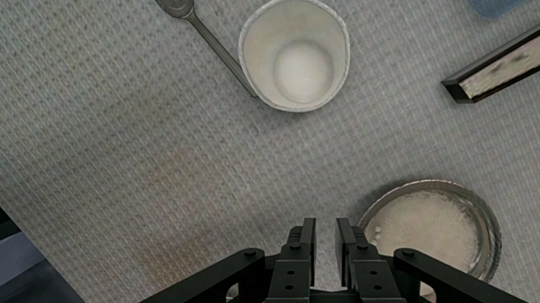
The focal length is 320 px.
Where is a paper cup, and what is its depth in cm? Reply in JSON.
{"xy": [306, 71], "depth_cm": 28.9}
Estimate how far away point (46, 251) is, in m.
0.335
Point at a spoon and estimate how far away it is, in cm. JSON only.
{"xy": [173, 3], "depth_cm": 28.0}
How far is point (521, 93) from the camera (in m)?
0.298
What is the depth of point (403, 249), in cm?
13.3
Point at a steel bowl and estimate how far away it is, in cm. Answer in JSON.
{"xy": [485, 257], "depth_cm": 29.8}
